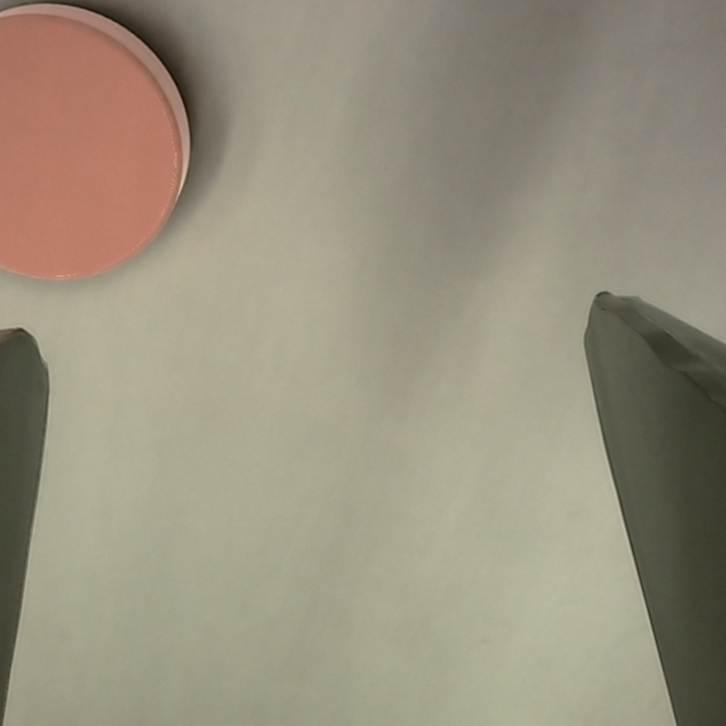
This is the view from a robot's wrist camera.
Tell me how far into the scene point (448, 203) sits, measured from the camera. Use centimetres. Leave out the unit. 25.7
Can you tell me the distance from the gripper's fingers to point (494, 394)? Use centimetres. Leave out the unit. 13.9
distance gripper fingertips→point (687, 262)? Use centimetres. Leave out the unit. 14.7
Should you shift left or right to be lined up with point (448, 203)? right
